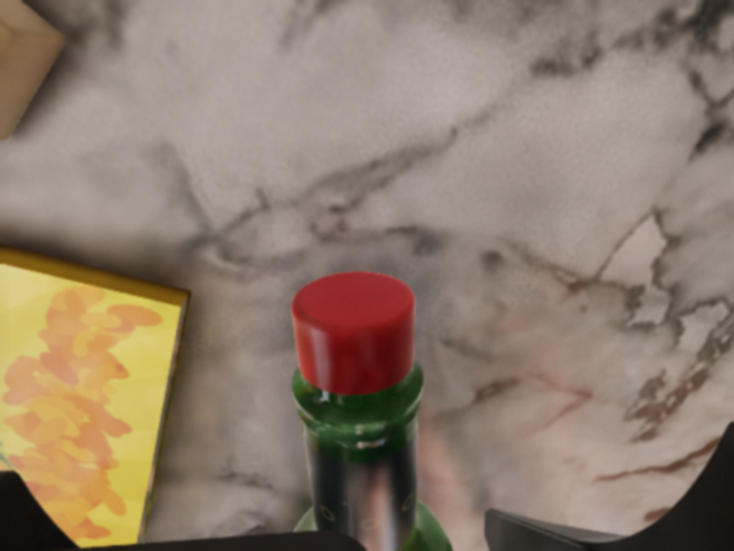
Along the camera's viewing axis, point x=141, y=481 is 116 mm out.
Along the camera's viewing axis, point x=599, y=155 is 96 mm out.
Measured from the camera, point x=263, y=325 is 108 mm away.
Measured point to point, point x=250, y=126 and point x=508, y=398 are 102 mm apart.
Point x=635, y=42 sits 86 mm from the camera.
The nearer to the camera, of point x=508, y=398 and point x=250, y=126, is point x=250, y=126.
